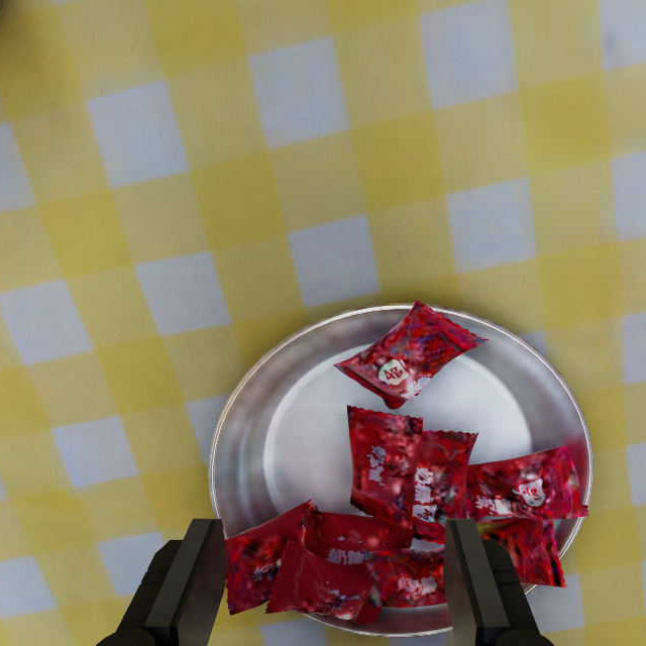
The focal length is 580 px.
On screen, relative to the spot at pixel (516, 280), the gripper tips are lower.
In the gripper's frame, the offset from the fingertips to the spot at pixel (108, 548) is 9.7cm to the left, 5.8cm down and 7.4cm forward.
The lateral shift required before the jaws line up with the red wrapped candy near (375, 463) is 1.3cm to the right.
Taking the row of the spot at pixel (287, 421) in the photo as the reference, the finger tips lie below it.
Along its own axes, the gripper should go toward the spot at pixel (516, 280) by 6.2cm to the right and 5.6cm up.
